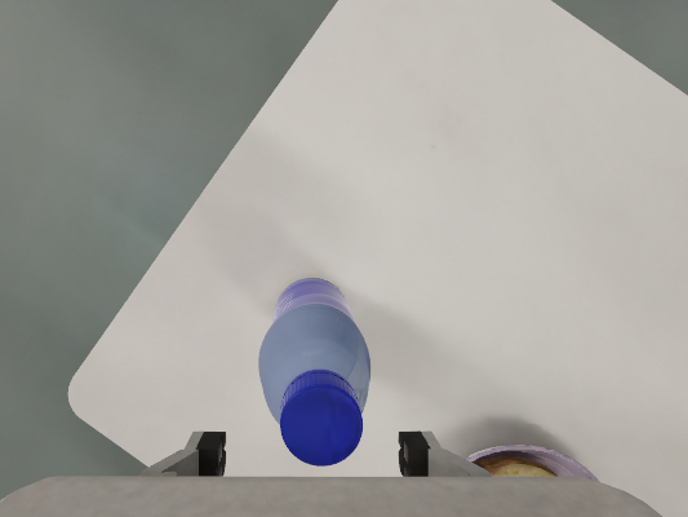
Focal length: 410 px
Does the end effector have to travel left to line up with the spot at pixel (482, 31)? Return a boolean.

False

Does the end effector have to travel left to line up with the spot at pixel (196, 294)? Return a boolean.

True

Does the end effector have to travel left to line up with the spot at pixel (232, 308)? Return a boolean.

True

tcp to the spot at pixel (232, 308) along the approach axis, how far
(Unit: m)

0.218 m

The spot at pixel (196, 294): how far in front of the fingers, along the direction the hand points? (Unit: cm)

21.8 cm

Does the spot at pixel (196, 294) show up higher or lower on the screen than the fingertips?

Higher

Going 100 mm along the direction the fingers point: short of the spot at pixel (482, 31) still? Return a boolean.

True

